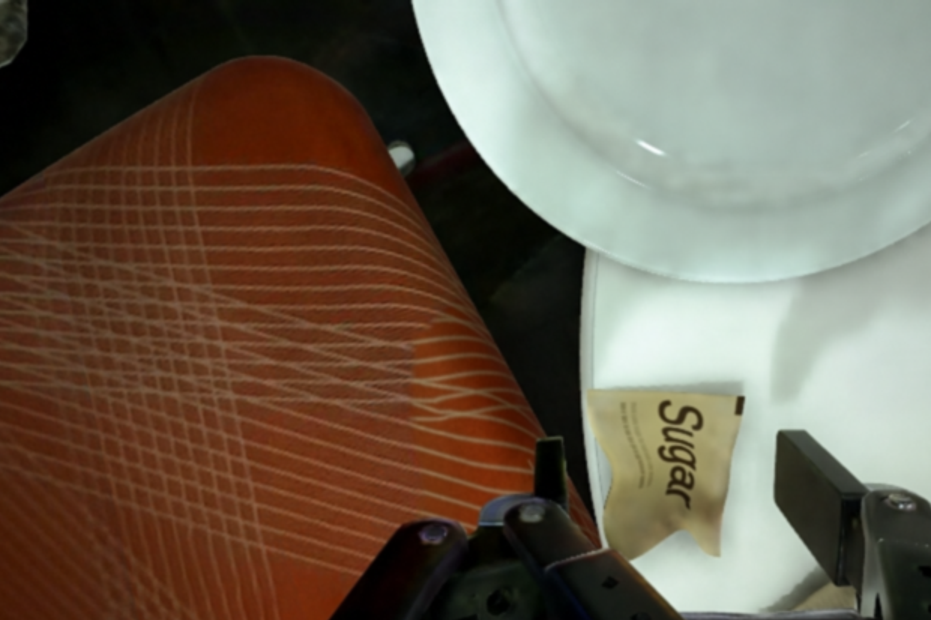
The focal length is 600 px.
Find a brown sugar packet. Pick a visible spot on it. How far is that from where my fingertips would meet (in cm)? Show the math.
Where the fingertips would meet: pixel (665, 459), depth ≈ 16.8 cm
Brown sugar packet: pixel (670, 451), depth ≈ 18.4 cm
Forward = object depth - fingertip depth = 18.4 - 16.8 = 1.6 cm
Right of the fingertips ≈ 0.5 cm
Down from the fingertips ≈ 0.1 cm
Distance = √(forward² + right² + down²) = √(1.6² + 0.5² + 0.1²) = 1.7 cm
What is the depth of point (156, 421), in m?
0.469
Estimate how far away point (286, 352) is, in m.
0.456
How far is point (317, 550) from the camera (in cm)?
48.7
